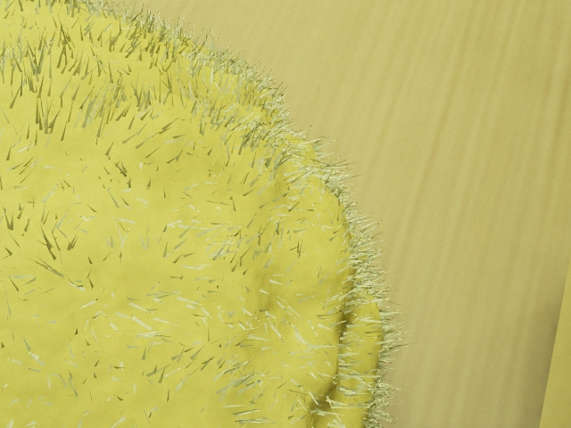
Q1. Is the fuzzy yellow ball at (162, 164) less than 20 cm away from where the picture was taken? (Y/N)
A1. Y

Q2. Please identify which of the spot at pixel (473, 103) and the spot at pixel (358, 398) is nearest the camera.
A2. The spot at pixel (358, 398)

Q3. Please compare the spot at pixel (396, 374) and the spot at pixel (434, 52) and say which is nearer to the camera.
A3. The spot at pixel (396, 374)

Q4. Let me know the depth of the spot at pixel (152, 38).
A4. Around 16.0 cm

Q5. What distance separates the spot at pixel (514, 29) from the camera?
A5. Around 29.3 cm

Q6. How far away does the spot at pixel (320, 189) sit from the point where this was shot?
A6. Around 16.9 cm

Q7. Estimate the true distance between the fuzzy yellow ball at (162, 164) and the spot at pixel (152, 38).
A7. Around 2.8 cm

